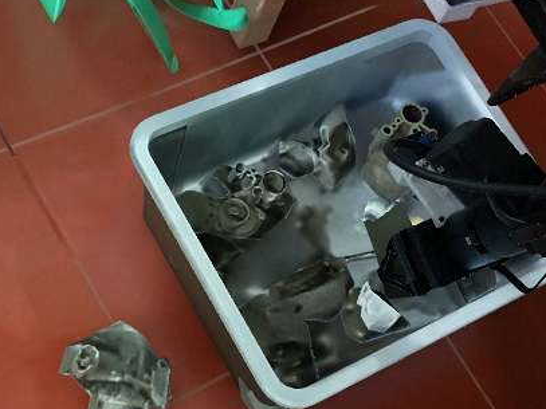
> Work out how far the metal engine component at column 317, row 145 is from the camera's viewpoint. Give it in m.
roughly 1.33 m
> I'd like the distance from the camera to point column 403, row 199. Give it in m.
roughly 1.40 m
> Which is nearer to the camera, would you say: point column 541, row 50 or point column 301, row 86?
point column 541, row 50
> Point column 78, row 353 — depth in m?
roughly 1.15 m
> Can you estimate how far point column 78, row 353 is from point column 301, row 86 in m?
roughly 0.35 m
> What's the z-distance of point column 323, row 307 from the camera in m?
roughly 1.27 m
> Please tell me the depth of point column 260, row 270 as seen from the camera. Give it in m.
roughly 1.31 m
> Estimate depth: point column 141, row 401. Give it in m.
roughly 1.17 m
